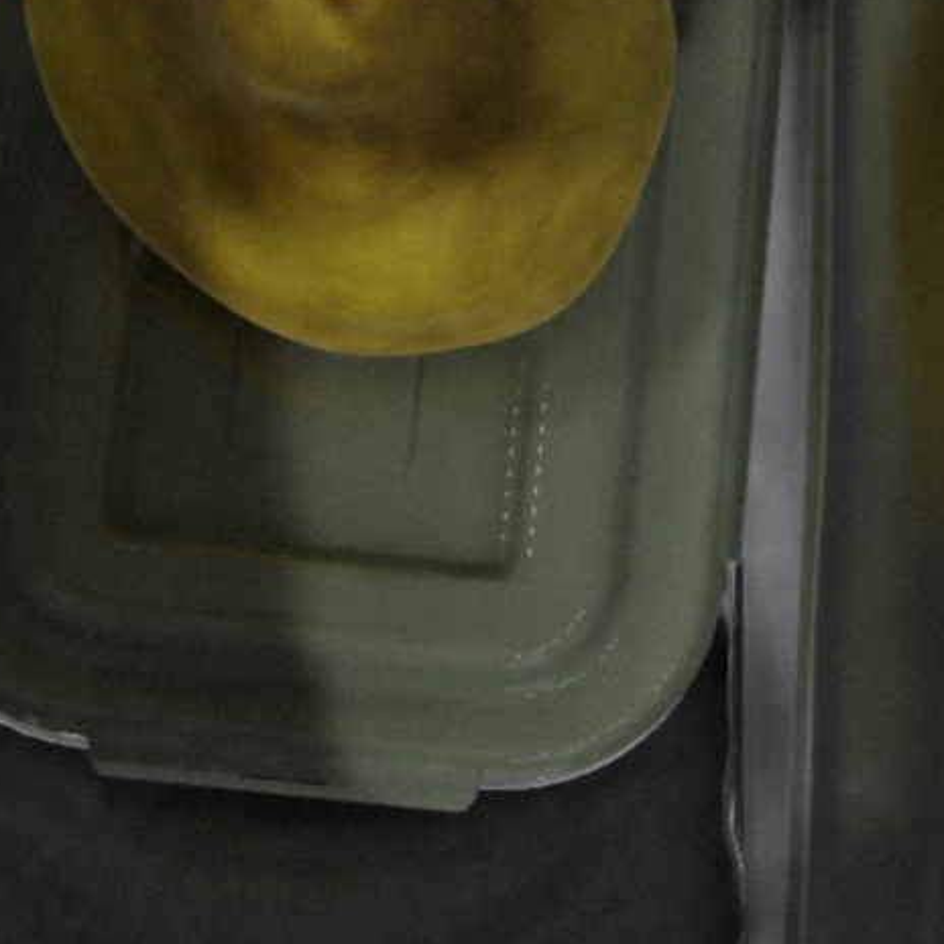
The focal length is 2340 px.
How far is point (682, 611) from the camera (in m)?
0.284
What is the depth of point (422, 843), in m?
0.338
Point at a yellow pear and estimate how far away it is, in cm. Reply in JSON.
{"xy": [267, 9], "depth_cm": 19.8}
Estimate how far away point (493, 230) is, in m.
0.238
